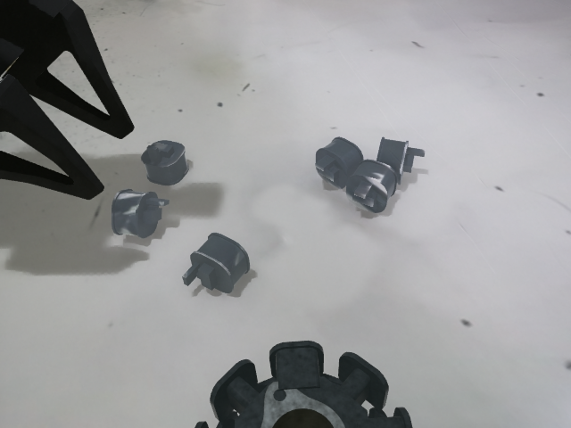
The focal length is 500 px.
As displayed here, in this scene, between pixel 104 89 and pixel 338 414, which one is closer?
pixel 338 414

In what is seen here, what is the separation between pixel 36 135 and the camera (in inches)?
9.49

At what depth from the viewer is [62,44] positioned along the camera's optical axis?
0.933 feet

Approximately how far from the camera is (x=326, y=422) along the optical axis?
0.614ft

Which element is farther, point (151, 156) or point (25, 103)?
point (151, 156)

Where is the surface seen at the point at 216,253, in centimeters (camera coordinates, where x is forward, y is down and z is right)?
(30.2, 2.4, -4.2)

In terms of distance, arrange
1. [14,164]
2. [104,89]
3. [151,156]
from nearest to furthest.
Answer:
[14,164], [104,89], [151,156]

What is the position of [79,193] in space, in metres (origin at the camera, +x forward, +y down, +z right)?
(0.283, -0.012, -0.116)

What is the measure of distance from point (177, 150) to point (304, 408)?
10.09 inches

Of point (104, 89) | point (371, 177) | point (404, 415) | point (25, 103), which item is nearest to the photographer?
point (404, 415)

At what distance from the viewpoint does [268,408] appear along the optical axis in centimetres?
18.7

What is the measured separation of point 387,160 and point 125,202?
18.5 cm

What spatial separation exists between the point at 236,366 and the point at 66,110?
8.27 inches

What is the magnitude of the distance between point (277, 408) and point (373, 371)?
0.039 m

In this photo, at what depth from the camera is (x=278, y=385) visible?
19.3cm

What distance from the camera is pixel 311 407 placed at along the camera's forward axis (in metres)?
0.186

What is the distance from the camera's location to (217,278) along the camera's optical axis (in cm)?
30.9

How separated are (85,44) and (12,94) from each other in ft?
0.235

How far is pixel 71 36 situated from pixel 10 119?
77 mm

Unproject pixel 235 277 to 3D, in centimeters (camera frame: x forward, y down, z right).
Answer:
(30.8, 3.9, -3.0)

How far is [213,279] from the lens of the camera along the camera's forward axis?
0.306m

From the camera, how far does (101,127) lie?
1.056ft
